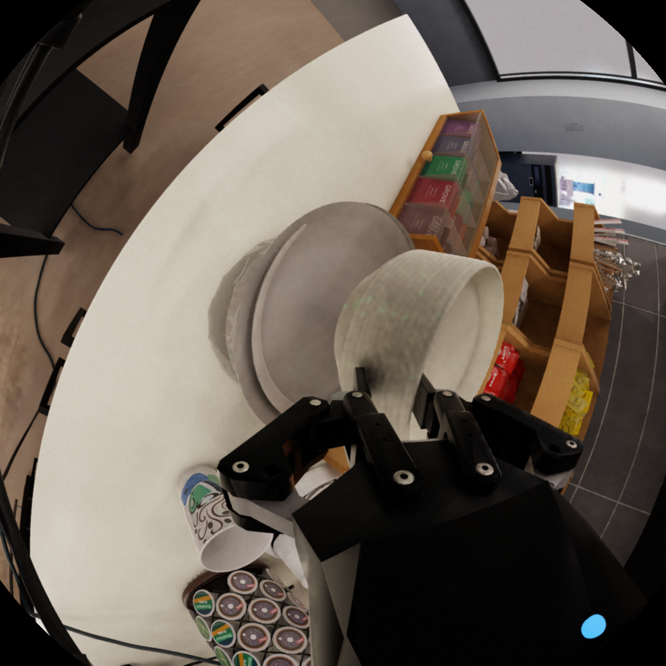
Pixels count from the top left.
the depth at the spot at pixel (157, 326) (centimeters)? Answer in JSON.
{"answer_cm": 22.9}
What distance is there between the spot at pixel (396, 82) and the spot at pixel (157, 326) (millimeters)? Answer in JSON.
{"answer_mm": 499}
